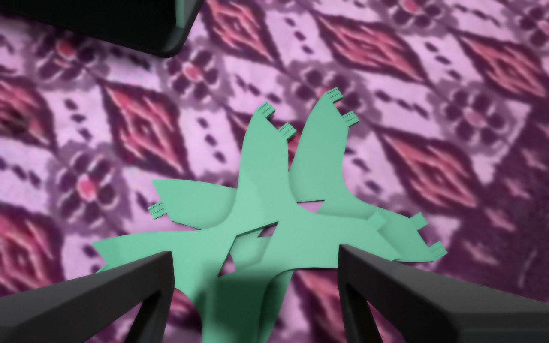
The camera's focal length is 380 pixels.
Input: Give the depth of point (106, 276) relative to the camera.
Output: Close to 9.0 centimetres.
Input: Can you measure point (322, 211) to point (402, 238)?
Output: Looks like 5.0 centimetres.
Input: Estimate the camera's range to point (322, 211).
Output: 23.4 centimetres, roughly.
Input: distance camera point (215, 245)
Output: About 22.1 centimetres from the camera.
